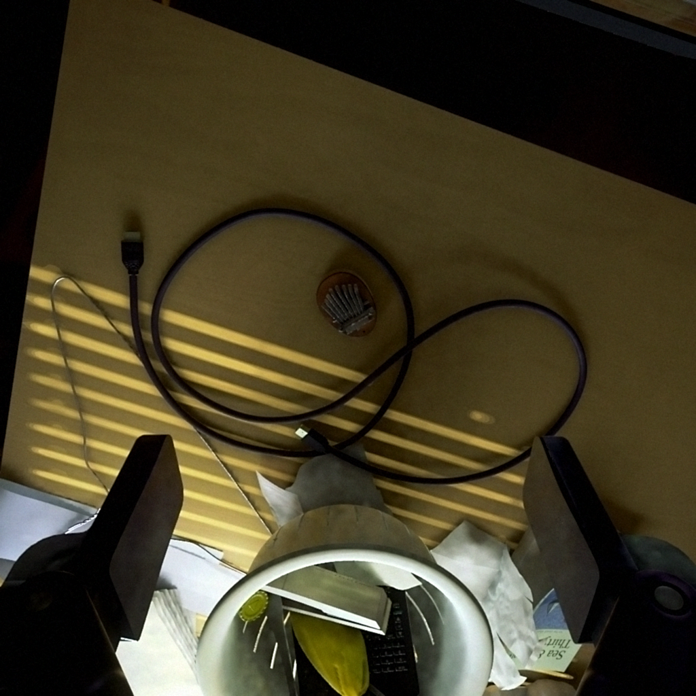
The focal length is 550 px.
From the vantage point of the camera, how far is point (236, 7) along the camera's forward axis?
3.299 ft

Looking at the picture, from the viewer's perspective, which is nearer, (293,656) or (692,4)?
(692,4)

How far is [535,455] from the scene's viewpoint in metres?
0.125

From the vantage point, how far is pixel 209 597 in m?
0.656

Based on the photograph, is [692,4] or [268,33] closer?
[692,4]

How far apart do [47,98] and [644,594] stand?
1.372 metres

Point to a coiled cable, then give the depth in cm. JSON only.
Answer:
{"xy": [131, 255], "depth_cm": 50.8}

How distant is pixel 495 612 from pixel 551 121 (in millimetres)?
1005

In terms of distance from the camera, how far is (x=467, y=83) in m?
1.053

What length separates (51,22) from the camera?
3.509ft

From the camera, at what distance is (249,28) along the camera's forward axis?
111.1 cm

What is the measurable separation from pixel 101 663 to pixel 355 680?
52.8 cm

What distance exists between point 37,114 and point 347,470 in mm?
1062

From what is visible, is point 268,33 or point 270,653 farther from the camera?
point 268,33

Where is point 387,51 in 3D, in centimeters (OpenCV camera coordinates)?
(6.6, -49.0, 90.3)

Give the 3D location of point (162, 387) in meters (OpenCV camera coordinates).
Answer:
(-0.189, 0.040, 0.555)

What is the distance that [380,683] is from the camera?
54.6 cm

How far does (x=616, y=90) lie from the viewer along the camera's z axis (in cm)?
116.4
